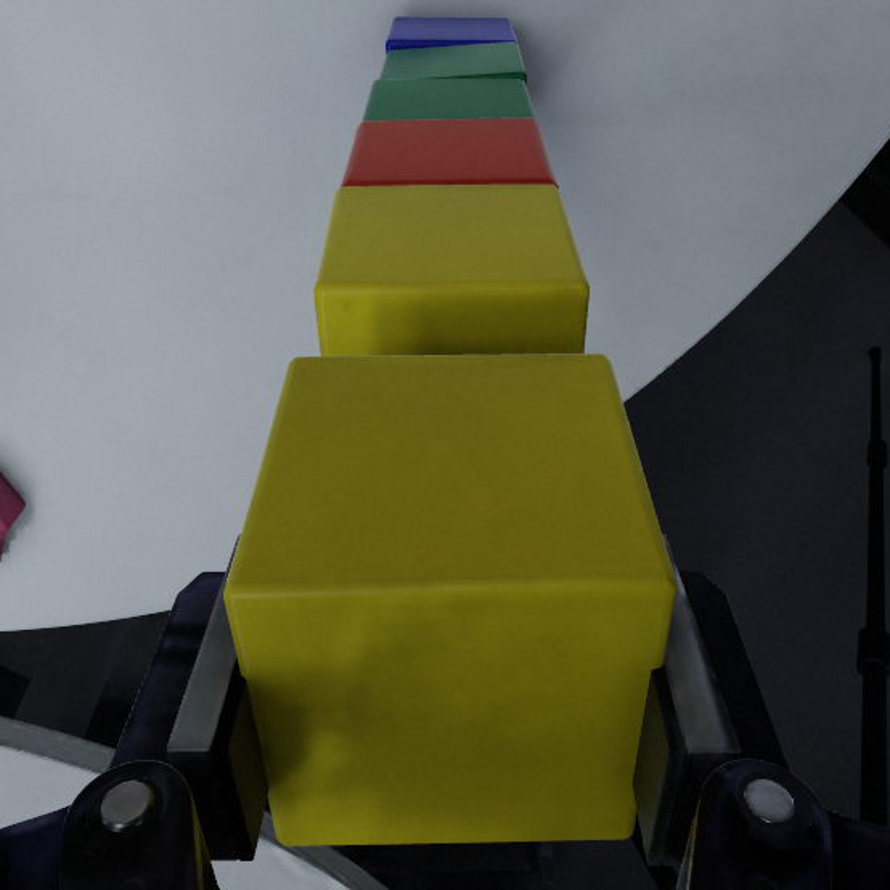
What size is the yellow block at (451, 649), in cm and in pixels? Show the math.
Actual span ≈ 6.7 cm
Endpoints: (446, 355), (455, 843)
Span in the image = √((455 − 446)² + (843 − 355)²) = 488 px
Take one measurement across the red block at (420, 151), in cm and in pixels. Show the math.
Actual span ≈ 4.8 cm
Endpoints: (350, 150), (547, 153)
Span in the image = √((547 − 350)² + (153 − 150)²) = 197 px
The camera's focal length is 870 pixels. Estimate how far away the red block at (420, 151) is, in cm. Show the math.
Depth = focal length × actual span / span in the image = 870 × 4.8 / 197 = 21.2 cm
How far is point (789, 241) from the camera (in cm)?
41.9
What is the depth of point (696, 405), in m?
1.359
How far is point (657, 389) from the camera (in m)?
1.341
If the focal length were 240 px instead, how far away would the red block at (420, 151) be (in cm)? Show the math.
Depth = focal length × actual span / span in the image = 240 × 4.8 / 197 = 5.8 cm
